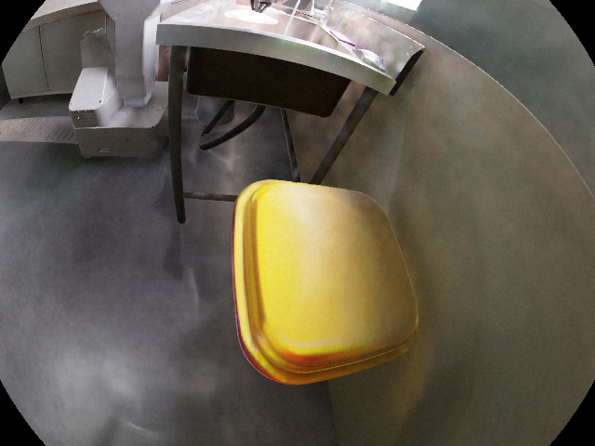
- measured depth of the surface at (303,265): 35.3 cm
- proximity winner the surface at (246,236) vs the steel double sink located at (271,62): The surface at (246,236)
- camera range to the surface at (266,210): 39.4 cm
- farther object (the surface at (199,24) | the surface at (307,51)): The surface at (307,51)
